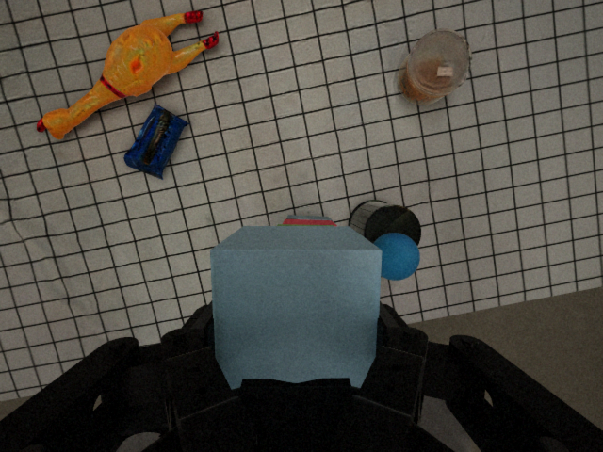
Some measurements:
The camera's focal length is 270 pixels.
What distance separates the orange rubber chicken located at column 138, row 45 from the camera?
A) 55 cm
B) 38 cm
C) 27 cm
B
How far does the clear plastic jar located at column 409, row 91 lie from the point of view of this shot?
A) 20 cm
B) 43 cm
B
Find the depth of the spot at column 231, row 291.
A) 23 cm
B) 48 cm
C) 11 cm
C
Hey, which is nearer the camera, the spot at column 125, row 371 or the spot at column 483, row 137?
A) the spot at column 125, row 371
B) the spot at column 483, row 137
A
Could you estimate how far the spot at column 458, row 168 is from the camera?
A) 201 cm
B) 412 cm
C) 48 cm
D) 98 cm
C
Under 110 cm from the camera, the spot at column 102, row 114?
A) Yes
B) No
A
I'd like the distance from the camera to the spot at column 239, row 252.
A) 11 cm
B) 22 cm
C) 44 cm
A
